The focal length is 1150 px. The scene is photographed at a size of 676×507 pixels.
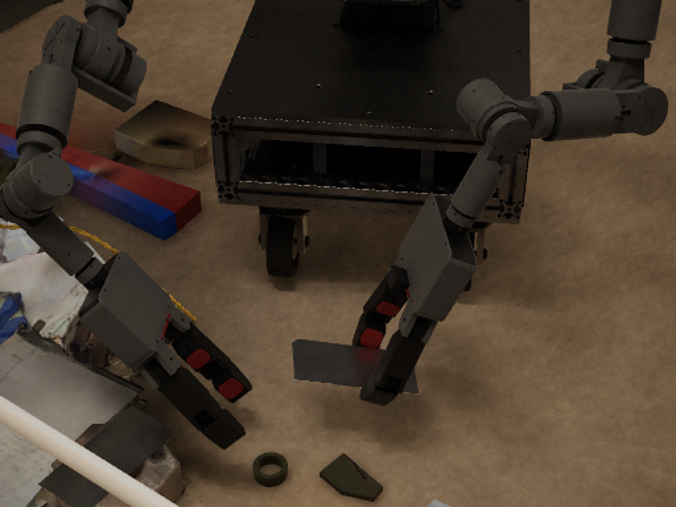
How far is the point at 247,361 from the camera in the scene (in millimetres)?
1981

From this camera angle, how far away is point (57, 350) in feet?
6.402

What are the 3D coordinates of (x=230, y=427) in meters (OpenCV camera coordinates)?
(-0.156, 0.251, 1.658)

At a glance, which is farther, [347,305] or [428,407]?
[347,305]

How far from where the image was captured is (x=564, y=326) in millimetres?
2045

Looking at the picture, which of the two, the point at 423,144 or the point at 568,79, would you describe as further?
the point at 568,79

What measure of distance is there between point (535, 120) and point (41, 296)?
0.912m

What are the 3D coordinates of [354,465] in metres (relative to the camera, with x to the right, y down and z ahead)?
(0.026, 0.329, 1.778)

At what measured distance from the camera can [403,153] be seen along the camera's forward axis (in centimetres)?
206.5

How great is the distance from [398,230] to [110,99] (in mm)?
726

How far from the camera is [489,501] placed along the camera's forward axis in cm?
173.8

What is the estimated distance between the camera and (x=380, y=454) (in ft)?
5.943

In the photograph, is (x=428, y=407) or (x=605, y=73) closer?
(x=605, y=73)

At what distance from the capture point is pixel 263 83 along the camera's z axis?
6.288 ft

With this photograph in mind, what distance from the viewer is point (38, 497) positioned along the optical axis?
174.9 centimetres

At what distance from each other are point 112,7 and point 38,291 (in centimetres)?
53.0

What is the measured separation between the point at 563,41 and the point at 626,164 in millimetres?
555
